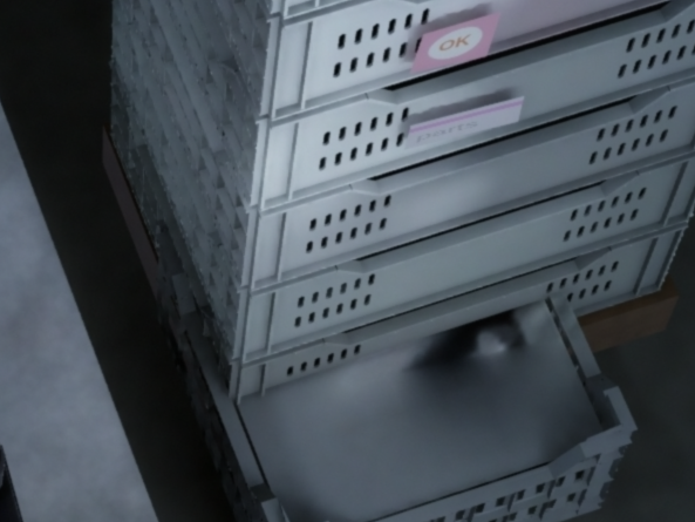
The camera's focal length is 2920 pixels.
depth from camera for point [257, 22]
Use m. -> about 2.32 m
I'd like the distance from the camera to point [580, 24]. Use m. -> about 2.47 m
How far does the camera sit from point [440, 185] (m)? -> about 2.67 m
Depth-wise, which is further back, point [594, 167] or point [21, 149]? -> point [21, 149]
